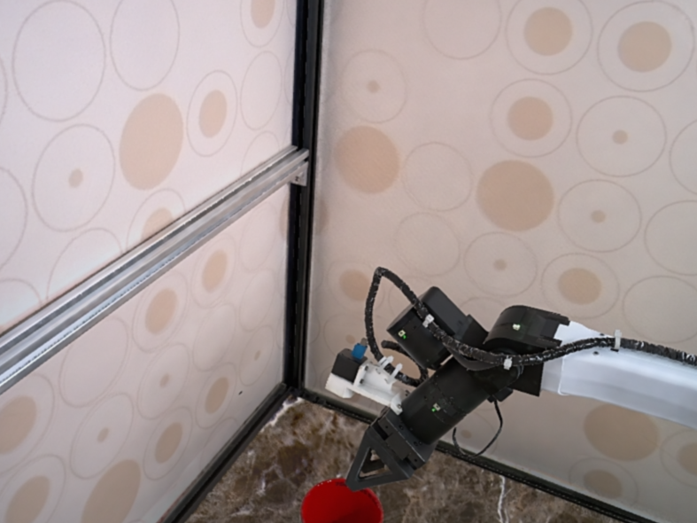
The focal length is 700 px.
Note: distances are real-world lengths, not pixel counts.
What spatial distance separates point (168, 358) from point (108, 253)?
22.4cm

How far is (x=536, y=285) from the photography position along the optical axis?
1013 millimetres

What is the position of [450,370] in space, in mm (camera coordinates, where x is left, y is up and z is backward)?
(-108, -115, -743)

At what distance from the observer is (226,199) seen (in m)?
0.89

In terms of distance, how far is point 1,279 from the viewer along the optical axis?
0.62 m

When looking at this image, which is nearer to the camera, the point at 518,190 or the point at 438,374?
the point at 438,374

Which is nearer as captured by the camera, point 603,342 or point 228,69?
point 603,342

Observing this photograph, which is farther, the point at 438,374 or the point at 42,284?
the point at 438,374

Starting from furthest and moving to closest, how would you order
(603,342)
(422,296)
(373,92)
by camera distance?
(373,92) > (422,296) > (603,342)

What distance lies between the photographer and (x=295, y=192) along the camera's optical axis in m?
1.08

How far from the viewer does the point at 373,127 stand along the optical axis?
100.9 cm

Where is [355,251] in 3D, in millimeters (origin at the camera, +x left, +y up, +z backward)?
(-11, 17, -1123)

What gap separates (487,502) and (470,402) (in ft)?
1.25

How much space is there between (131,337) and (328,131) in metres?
0.42

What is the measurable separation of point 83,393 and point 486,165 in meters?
0.59

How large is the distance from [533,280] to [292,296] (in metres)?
0.40

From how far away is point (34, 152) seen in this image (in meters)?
0.60

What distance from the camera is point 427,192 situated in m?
1.02

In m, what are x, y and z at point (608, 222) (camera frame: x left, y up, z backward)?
(-0.345, 0.052, -0.922)

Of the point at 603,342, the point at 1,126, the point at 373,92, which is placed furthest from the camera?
the point at 373,92

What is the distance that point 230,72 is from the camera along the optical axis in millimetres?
845

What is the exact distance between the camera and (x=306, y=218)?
3.605ft

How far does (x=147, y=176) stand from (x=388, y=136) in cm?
38.3
